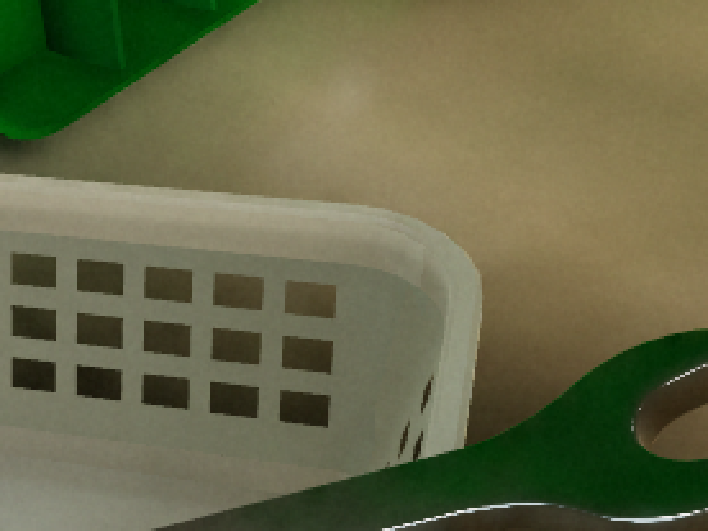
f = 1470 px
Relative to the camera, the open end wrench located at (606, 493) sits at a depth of 16.4 cm.
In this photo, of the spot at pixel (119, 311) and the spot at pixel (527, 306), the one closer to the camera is the spot at pixel (119, 311).
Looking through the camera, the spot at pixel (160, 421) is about 25.5 cm away.
